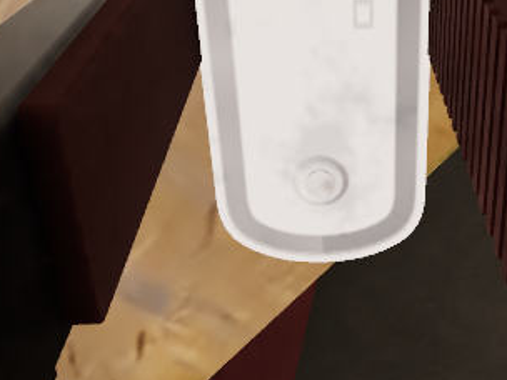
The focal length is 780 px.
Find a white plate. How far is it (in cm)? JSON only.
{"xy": [312, 22], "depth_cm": 12.5}
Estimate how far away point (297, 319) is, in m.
1.142
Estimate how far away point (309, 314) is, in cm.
113.8
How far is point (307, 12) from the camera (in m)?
0.124
